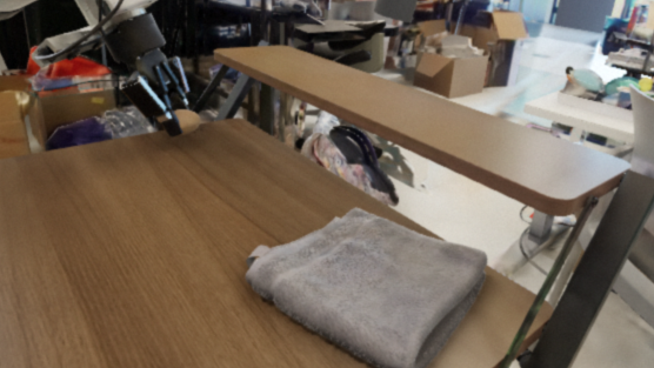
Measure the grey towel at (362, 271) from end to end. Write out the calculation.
Physical size ≈ 17.6 cm
Edges: (301, 237), (459, 325)
Size in pixels = √((459 − 301)² + (325 − 237)²) = 181 px
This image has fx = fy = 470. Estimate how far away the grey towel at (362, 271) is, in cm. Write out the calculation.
Distance from the camera = focal length × physical size / size in pixels = 470 × 17.6 / 181 = 45.7 cm
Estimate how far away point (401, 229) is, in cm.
50.8
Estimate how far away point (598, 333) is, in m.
1.421
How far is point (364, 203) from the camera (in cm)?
60.3
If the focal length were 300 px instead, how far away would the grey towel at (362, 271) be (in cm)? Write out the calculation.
Distance from the camera = focal length × physical size / size in pixels = 300 × 17.6 / 181 = 29.2 cm
